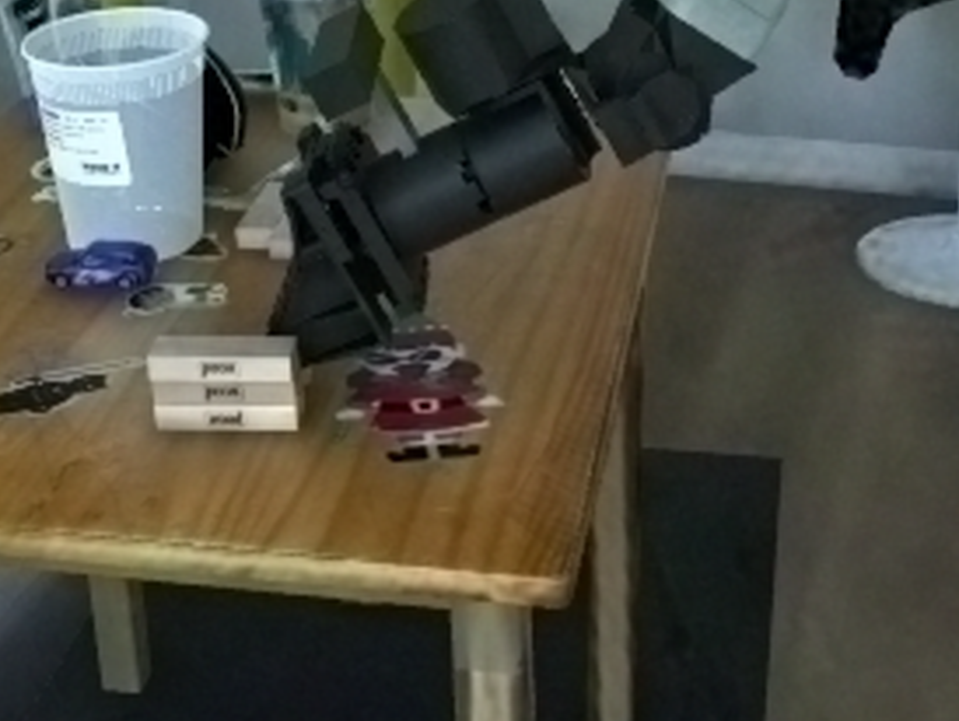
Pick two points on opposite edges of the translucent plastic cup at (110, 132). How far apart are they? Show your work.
Physical size ~ 9.6 cm
Endpoints: (45, 130), (202, 136)
Size in the image = sqrt((202 - 45)**2 + (136 - 130)**2) = 157 px
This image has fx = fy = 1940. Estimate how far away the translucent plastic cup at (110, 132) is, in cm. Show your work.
Depth = focal length * physical size / size in the image = 1940 * 9.6 / 157 = 118.6 cm
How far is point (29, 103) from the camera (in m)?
1.449
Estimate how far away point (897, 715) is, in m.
2.193
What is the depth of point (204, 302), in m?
1.160
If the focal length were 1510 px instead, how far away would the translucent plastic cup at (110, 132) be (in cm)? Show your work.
Depth = focal length * physical size / size in the image = 1510 * 9.6 / 157 = 92.3 cm
